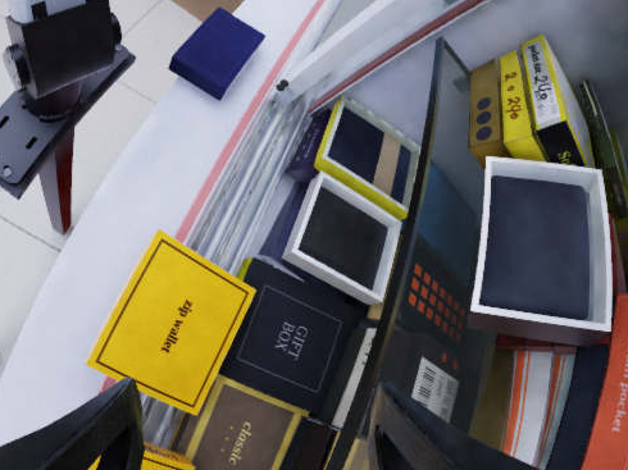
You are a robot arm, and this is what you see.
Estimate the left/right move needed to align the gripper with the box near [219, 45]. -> left: 1.9 inches
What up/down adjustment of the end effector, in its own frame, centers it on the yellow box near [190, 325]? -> down: 3.9 inches
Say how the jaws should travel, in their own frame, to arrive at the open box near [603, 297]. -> right: 8.7 inches, then down: 0.6 inches, then forward: 2.5 inches
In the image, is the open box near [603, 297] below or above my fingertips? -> above
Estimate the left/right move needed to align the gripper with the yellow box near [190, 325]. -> left: 2.3 inches
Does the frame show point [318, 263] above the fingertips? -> yes
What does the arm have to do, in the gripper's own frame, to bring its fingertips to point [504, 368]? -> right: 7.8 inches, then down: 4.1 inches, then forward: 4.4 inches
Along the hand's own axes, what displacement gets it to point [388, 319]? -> right: 2.9 inches, then down: 1.3 inches, then forward: 3.6 inches
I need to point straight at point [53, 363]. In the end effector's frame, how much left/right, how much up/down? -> left: 7.8 inches, then down: 5.5 inches
